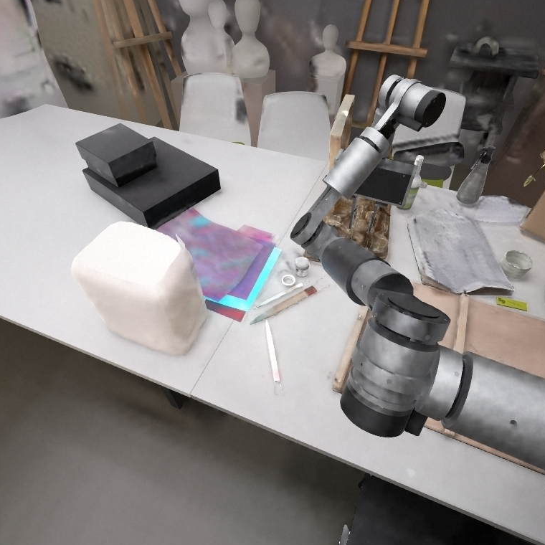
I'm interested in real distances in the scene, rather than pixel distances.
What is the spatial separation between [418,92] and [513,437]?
0.495m

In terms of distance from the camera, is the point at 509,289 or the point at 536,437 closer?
the point at 536,437

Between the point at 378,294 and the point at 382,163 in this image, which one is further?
the point at 382,163

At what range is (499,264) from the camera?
1.177m

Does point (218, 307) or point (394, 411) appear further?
point (218, 307)

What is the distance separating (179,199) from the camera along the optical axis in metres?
1.336

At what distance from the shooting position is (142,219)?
1281 millimetres

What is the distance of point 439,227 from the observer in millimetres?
1290

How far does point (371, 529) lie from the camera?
1045 mm

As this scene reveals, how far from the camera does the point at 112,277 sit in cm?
80.4

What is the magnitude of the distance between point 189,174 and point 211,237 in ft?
0.986

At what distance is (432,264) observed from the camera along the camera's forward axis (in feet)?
3.860

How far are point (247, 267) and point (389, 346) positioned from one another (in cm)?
87.0

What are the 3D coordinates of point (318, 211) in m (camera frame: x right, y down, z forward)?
(0.080, -0.108, 0.615)

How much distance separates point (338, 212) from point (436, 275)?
379 mm

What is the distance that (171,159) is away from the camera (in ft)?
4.794

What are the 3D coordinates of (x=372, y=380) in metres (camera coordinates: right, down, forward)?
(0.100, 0.108, 0.349)
